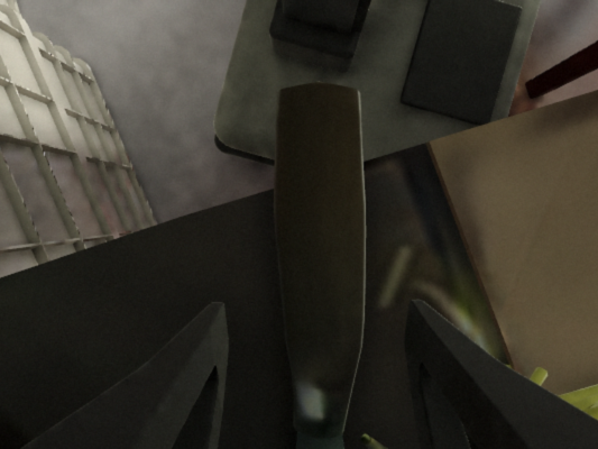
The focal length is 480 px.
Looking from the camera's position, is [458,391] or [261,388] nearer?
[458,391]

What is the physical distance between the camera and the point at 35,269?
14.9 cm

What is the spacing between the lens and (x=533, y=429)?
0.06m

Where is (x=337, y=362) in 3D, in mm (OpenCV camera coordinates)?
(11, 38, 134)

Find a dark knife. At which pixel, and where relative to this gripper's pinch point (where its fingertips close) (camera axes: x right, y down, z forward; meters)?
(316, 269), offset (0.001, -0.011, 0.014)

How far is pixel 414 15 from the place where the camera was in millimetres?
774

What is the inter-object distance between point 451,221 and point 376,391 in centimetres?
5.7

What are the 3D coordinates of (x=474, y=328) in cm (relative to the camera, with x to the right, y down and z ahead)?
(5.4, 3.2, 14.8)

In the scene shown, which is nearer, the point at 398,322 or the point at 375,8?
the point at 398,322

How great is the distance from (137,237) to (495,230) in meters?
0.11

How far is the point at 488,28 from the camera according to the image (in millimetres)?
767

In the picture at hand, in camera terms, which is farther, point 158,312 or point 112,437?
point 158,312

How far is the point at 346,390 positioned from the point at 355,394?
0.045 ft

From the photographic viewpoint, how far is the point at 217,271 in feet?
0.49

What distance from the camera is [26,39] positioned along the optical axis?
0.72 metres

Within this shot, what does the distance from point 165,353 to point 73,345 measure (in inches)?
3.15

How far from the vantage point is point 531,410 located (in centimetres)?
6.6

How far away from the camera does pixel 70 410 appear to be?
0.15m
